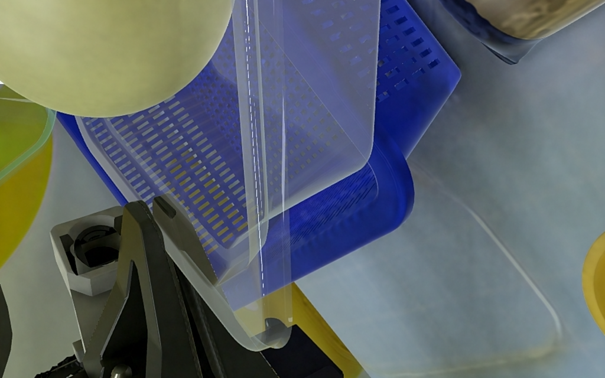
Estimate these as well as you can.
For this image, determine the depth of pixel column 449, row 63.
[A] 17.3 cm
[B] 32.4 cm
[B] 32.4 cm
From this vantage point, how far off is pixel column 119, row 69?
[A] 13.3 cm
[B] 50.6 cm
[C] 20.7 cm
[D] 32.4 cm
[A] 13.3 cm
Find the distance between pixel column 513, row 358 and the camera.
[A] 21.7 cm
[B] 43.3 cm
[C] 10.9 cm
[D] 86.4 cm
[B] 43.3 cm
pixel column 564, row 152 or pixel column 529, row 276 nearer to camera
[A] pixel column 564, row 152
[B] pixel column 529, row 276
[A] pixel column 564, row 152
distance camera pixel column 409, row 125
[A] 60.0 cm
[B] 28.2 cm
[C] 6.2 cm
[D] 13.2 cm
[B] 28.2 cm
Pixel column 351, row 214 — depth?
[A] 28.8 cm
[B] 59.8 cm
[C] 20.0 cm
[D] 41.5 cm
[A] 28.8 cm
